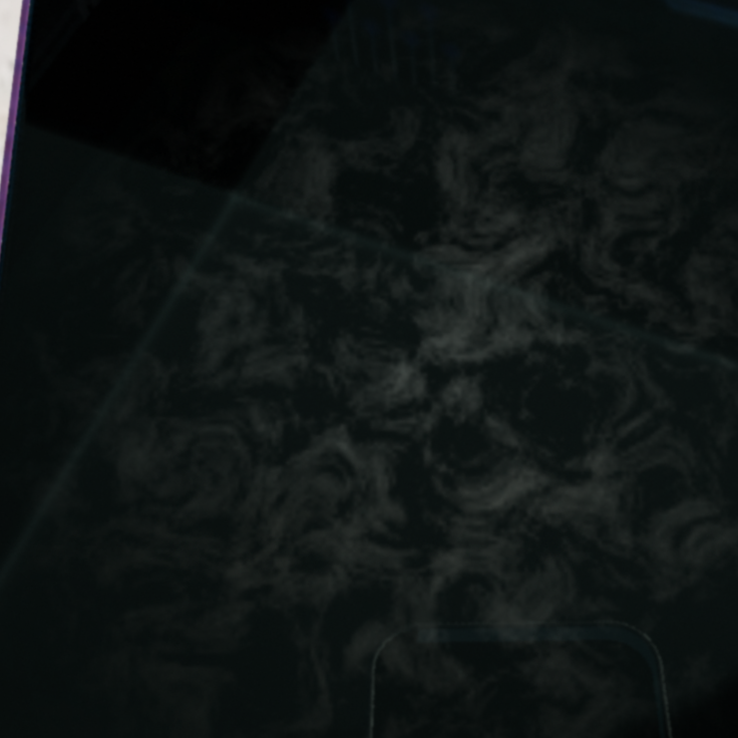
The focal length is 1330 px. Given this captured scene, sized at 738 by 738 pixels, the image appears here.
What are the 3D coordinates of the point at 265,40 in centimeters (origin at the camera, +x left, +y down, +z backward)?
(0.9, -2.7, -11.0)

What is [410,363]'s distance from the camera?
102 mm

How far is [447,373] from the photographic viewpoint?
10.1 centimetres

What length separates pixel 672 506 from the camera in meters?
0.10

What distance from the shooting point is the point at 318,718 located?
0.310 feet

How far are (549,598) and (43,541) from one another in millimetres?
37

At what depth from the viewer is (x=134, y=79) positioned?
11.0cm

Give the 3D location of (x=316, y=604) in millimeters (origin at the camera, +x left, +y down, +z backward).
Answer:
(4, 17, -97)

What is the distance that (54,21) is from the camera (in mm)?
112

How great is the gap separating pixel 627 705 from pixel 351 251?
0.130 ft

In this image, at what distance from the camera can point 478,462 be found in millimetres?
99

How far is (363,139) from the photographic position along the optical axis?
0.11 meters

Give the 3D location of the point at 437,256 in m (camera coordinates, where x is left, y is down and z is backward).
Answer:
(-0.005, -0.009, -0.104)

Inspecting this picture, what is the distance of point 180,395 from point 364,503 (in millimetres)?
16

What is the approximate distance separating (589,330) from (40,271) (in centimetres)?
4.3

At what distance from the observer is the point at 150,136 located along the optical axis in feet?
0.36
